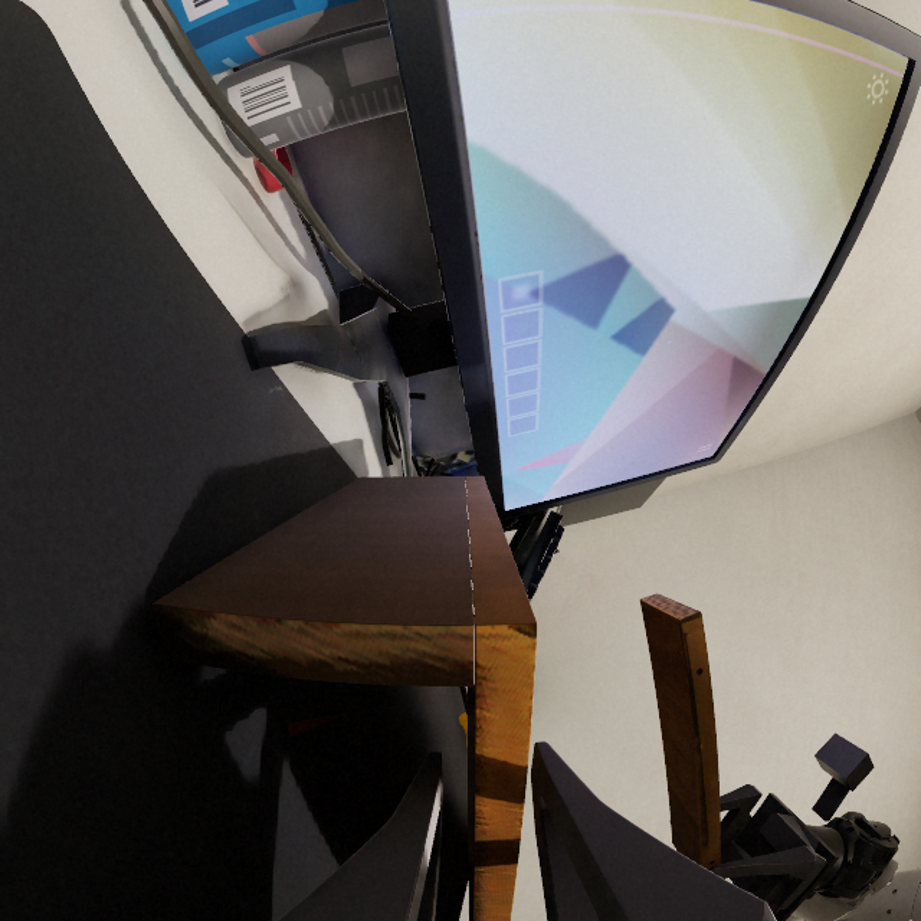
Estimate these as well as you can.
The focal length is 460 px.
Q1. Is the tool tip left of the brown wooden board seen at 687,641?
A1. yep

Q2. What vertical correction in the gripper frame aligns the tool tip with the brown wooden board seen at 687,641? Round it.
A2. down 3 centimetres

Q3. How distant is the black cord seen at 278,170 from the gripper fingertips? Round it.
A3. 23 centimetres

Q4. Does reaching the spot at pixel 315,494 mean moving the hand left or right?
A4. left

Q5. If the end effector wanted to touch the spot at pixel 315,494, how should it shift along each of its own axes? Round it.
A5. left 7 centimetres; up 4 centimetres; forward 11 centimetres

